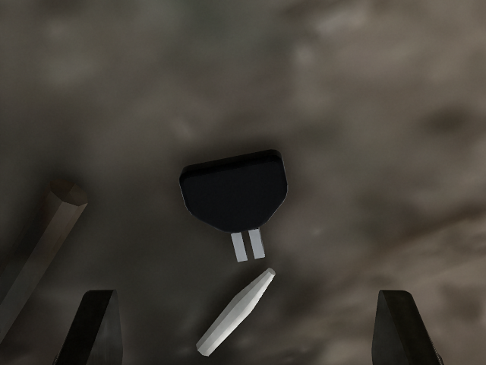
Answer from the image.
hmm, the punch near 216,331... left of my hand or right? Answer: Easy: left.
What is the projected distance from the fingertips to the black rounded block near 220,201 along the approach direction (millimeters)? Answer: 73 millimeters forward.
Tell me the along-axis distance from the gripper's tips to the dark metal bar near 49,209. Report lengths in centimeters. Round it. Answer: The dark metal bar near 49,209 is 7 centimeters ahead.
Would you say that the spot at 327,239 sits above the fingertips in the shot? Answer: Yes.
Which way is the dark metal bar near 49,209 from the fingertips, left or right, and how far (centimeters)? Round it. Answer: Probably 7 centimeters left.
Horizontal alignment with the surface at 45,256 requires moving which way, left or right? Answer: For the surface at 45,256, it's left.
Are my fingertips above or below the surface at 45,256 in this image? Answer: The fingertips appear below the surface at 45,256 in the image.
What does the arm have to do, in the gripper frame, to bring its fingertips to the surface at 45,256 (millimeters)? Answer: Go 77 millimeters left, 26 millimeters down and 69 millimeters forward.
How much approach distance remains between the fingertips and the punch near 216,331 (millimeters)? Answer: I'd say 75 millimeters.
